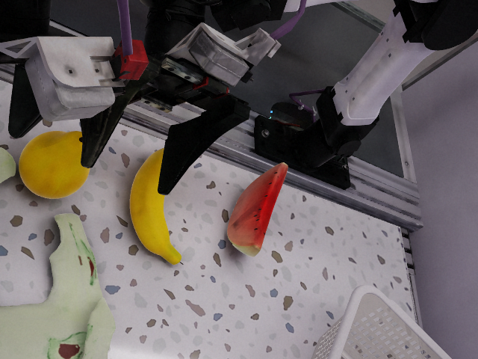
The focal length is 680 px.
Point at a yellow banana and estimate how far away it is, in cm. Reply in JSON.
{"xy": [158, 242], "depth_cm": 80.4}
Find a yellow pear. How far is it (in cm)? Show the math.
Location: (57, 176)
Opposite edges: (46, 132), (60, 198)
Apparent size = √((60 − 46)² + (198 − 132)²) = 67 px
Actual size ≈ 7.4 cm
Distance from the camera = focal length × actual size ÷ apparent size = 680 × 7.4 ÷ 67 = 75.1 cm
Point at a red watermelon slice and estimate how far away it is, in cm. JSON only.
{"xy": [252, 227], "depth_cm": 87.3}
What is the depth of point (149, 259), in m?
0.823
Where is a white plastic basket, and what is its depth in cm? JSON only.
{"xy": [345, 349], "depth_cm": 94.7}
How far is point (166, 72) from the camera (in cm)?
64.9
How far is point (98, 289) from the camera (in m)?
0.747
